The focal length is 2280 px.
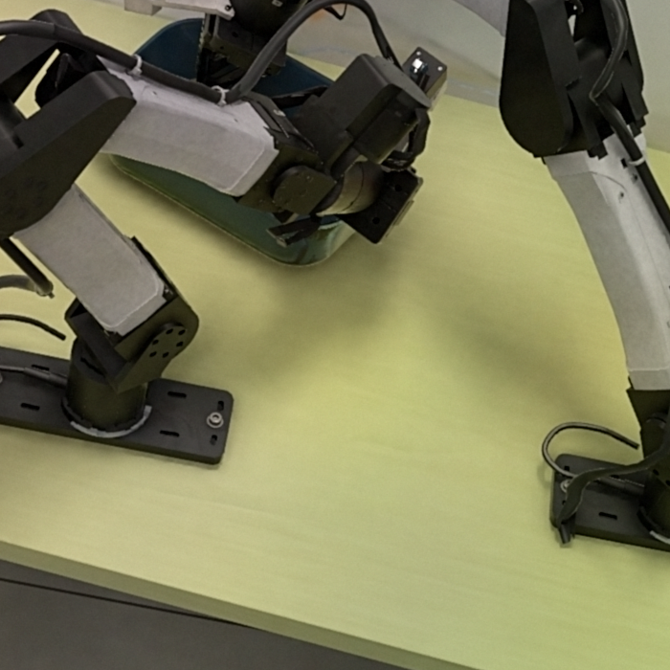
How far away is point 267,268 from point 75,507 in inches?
11.97

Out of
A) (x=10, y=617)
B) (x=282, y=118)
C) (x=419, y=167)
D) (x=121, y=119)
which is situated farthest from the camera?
(x=10, y=617)

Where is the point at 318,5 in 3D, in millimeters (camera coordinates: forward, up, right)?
(1699, 245, -12)

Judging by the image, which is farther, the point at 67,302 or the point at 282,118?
the point at 67,302

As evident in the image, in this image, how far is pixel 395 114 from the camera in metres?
1.683

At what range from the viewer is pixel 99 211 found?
158.5 centimetres

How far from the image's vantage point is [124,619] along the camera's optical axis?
2.552m

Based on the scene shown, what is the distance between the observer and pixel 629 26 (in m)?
1.667

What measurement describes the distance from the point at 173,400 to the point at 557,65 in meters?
0.413

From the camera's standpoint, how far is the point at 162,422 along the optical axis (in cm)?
178.0

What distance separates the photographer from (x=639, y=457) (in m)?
1.859

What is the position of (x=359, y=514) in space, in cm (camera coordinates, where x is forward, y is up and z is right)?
(177.3, -14.0, 1.9)

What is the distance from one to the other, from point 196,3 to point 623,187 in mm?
406

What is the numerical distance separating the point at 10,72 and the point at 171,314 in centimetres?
27.8

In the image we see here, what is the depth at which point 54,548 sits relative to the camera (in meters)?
1.704

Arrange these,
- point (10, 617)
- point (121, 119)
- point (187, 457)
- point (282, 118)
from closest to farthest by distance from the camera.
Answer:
point (121, 119) → point (282, 118) → point (187, 457) → point (10, 617)

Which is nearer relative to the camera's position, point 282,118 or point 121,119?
point 121,119

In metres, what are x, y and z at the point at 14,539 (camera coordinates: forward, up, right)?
(1.703, -0.153, -0.240)

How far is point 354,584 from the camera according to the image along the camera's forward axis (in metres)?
1.729

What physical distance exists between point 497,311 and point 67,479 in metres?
0.413

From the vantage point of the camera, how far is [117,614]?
8.382 feet

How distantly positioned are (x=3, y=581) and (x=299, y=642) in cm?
34.0
